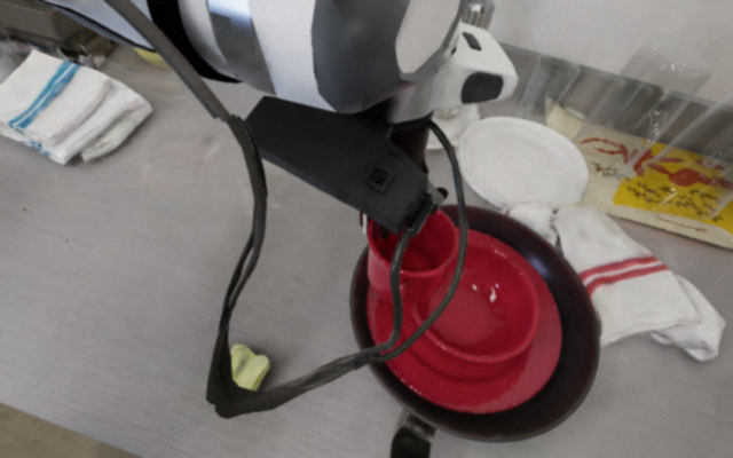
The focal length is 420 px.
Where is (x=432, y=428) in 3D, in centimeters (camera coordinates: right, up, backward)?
(7.0, -21.2, -44.3)

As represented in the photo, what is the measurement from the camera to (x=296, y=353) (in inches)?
20.48

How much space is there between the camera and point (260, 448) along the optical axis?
0.458 meters

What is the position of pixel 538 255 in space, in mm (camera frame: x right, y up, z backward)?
(248, -39, -598)

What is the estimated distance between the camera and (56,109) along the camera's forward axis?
63.8 cm

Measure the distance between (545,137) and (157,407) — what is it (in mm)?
748

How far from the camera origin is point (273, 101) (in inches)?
11.16

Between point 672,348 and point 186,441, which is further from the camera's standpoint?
point 672,348

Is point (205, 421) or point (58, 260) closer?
point (205, 421)

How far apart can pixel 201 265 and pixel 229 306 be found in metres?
0.347

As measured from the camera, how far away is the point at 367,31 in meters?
0.144

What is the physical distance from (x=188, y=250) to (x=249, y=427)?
0.255 meters

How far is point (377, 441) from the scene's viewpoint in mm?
474

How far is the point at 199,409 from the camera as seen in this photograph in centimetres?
47.3

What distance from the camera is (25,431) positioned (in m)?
1.220

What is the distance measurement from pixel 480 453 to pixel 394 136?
38.6cm
